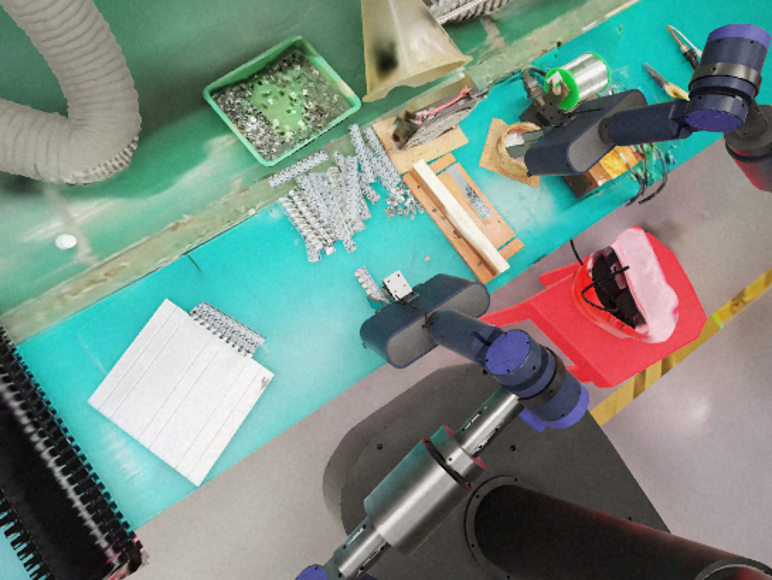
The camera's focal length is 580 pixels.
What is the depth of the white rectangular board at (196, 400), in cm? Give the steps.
Actual size: about 19.5 cm
Opposite edges: (127, 349), (236, 430)
Size in pixels = sqrt((236 - 127)^2 + (430 - 349)^2) = 136 px
Distance from the camera = focal length * actual size / size in pixels = 580 * 19.5 / 136 = 83.2 cm
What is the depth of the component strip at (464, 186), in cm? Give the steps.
Actual size: about 10.3 cm
Opposite edges: (449, 167), (487, 216)
Size in pixels = sqrt((487 - 449)^2 + (216 - 167)^2) = 62 px
Distance from the camera = focal length * actual size / size in pixels = 580 * 10.3 / 62 = 96.4 cm
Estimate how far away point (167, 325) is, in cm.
85.0
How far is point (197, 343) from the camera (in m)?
0.848
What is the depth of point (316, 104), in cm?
98.9
